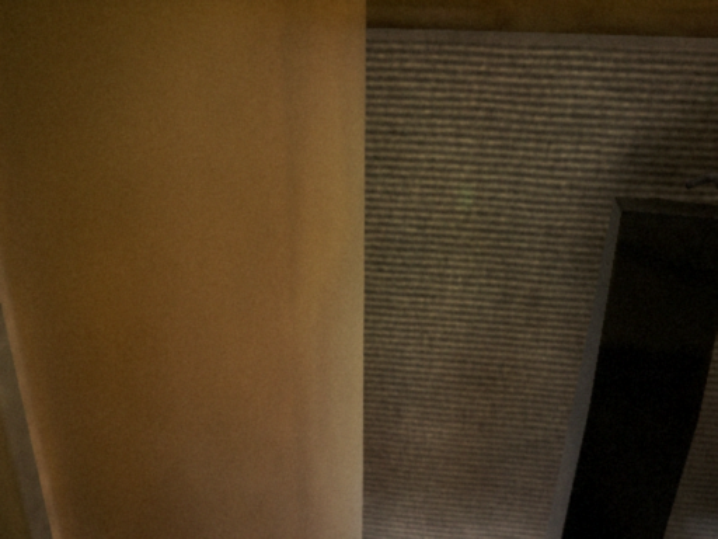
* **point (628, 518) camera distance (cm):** 50.9
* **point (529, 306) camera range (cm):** 57.9
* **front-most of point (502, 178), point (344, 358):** point (344, 358)
